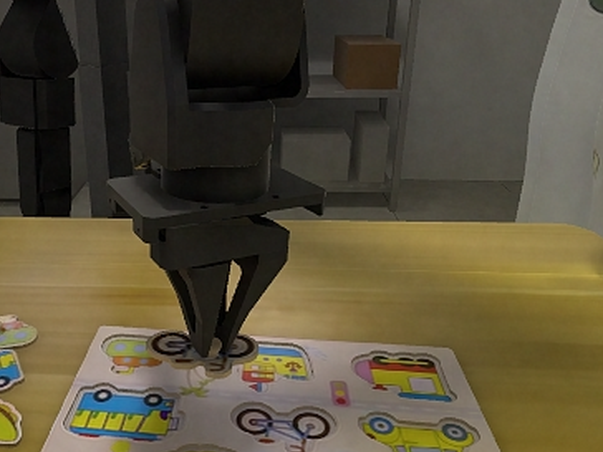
Input: How far is the spot at pixel (272, 317) from the spot at pixel (35, 9) in centimetres? Number only.
Output: 62.7
Input: How far is the spot at pixel (105, 50) from the spot at pixel (481, 431) in centimetres? Number only.
Output: 65.1
Input: How far is the spot at pixel (227, 436) from the spot at pixel (130, 414) in centimetres? Number only.
Output: 7.0
Input: Distance of the spot at pixel (130, 414) from the lens in centimetres? Number only.
Output: 39.7
Input: Checking: how far is the spot at pixel (481, 431) from my camera right now in centimetres? Number only.
Output: 41.2
Input: Who's closer to the camera, the spot at pixel (227, 436) or the spot at pixel (105, 50)?
Output: spot at pixel (227, 436)
Input: what depth is the spot at pixel (35, 9) at
Use centimetres. Number only.
Output: 83.0
Input: Given the spot at pixel (277, 199) and the spot at pixel (272, 317), return the one closer to the camera.
Output: spot at pixel (277, 199)
